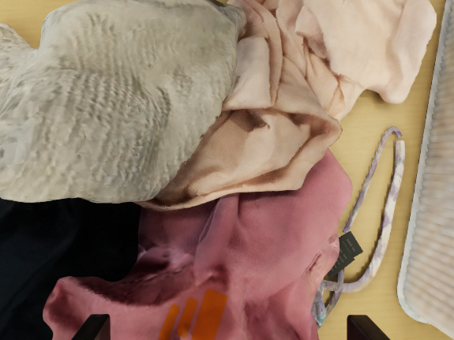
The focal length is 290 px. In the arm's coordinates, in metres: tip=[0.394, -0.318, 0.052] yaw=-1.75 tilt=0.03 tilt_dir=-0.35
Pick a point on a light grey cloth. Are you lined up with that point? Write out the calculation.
Light grey cloth: at (119, 129)
Where the gripper would land: (224, 282)
Offset right in the image ≈ -0.047 m
Offset up in the image ≈ 0.079 m
Image right, in the arm's axes = (cos(yaw), sin(yaw)) = (cos(-1.75), sin(-1.75)) = (-0.178, -0.984)
Image up, in the arm's axes = (-sin(yaw), cos(yaw)) = (0.984, -0.178)
Move = offset right × image right + offset up × image up = -0.047 × (-0.178, -0.984) + 0.079 × (0.984, -0.178) = (0.086, 0.032) m
New position = tip + move = (0.394, -0.318) + (0.086, 0.032) = (0.480, -0.286) m
Distance to move = √(0.086² + 0.032²) = 0.092 m
Lined up (within 0.02 m)? 0.092 ≥ 0.02, so no
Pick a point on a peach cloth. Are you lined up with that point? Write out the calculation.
Peach cloth: at (261, 132)
Where the gripper would land: (224, 282)
Offset right in the image ≈ 0.022 m
Offset up in the image ≈ 0.081 m
Image right, in the arm's axes = (cos(yaw), sin(yaw)) = (cos(-1.75), sin(-1.75)) = (-0.178, -0.984)
Image up, in the arm's axes = (-sin(yaw), cos(yaw)) = (0.984, -0.178)
Move = offset right × image right + offset up × image up = 0.022 × (-0.178, -0.984) + 0.081 × (0.984, -0.178) = (0.076, -0.036) m
New position = tip + move = (0.394, -0.318) + (0.076, -0.036) = (0.470, -0.354) m
Distance to move = √(0.076² + (-0.036)²) = 0.084 m
Lined up (within 0.02 m)? 0.084 ≥ 0.02, so no
